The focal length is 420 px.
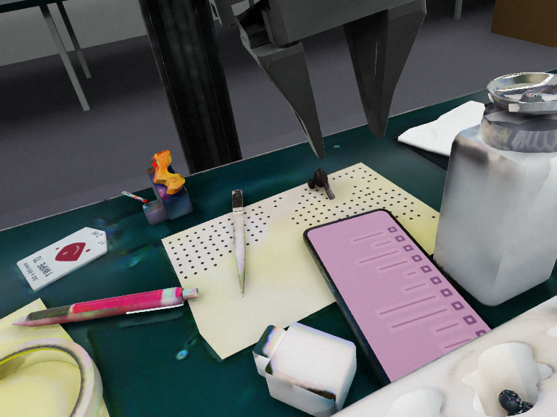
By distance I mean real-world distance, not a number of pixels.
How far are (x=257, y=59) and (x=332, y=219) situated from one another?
0.194m

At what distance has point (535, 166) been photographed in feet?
0.674

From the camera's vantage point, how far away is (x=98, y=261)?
0.359m

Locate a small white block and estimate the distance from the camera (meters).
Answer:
[309, 359], 0.225 meters

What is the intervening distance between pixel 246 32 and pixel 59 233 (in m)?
0.298

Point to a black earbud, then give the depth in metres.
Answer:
(318, 177), 0.389 metres

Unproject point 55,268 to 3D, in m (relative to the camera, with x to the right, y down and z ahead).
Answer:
(-0.189, 0.051, 0.353)

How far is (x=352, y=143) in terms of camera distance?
47.0 centimetres

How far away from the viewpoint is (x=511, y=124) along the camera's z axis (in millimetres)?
212

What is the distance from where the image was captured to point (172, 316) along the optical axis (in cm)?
29.7

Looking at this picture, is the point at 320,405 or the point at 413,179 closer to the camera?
the point at 320,405

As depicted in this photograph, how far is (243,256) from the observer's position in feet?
1.070

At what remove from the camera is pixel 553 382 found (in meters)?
0.157

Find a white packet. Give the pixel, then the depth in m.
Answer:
(80, 242), 0.380 m

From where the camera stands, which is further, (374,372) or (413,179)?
(413,179)

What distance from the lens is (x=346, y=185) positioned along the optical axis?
1.304ft

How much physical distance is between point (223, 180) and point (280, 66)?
0.262 metres

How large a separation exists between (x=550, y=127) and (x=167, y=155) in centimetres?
31.7

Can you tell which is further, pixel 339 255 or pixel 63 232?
pixel 63 232

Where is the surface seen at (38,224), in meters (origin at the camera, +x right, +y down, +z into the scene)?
(-0.242, 0.016, 0.421)

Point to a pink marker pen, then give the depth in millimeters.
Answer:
(54, 316), 296 millimeters
